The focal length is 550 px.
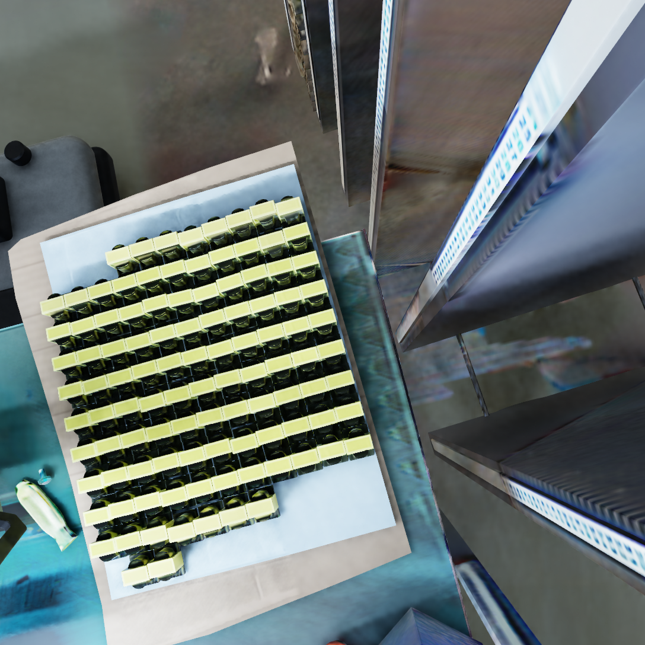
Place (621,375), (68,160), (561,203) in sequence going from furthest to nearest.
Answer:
(68,160) > (621,375) > (561,203)

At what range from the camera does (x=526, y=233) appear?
31.2cm

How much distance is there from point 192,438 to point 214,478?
39 mm

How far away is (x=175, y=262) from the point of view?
426 millimetres

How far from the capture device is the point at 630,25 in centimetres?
15.6

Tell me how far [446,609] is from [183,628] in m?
0.20

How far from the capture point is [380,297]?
0.44 m

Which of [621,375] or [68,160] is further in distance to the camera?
[68,160]

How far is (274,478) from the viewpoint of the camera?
41.4cm

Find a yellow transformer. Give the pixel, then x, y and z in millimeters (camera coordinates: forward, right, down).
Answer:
[168,568], at (393, -111, 177)

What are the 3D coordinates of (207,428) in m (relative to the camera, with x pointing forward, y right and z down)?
(0.410, -0.087, 0.079)

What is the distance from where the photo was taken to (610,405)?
0.62 metres

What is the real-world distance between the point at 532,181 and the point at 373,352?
0.21 metres

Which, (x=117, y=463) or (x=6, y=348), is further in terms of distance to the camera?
(x=6, y=348)

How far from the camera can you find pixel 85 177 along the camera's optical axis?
3.392 ft

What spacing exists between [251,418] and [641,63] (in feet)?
1.10

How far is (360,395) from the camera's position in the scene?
0.43m

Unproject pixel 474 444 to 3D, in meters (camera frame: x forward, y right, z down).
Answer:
(0.640, 0.174, 0.140)
